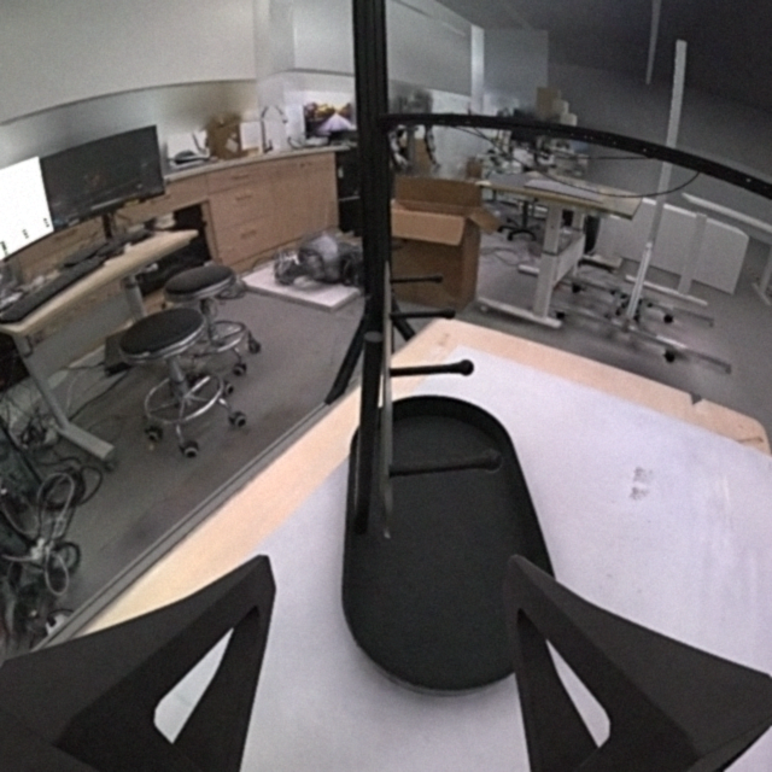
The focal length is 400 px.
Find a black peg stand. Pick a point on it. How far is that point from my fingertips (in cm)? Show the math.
Where the fingertips would meet: at (388, 577), depth ~ 9.9 cm
Black peg stand: at (450, 456), depth ~ 39.0 cm
Forward = object depth - fingertip depth = 39.0 - 9.9 = 29.1 cm
Right of the fingertips ~ 6.4 cm
Down from the fingertips ~ 1.9 cm
Straight-line distance = sqrt(forward**2 + right**2 + down**2) = sqrt(29.1**2 + 6.4**2 + 1.9**2) = 29.9 cm
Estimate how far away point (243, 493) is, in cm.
38.7
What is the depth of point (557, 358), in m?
0.582
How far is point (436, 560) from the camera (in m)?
0.297
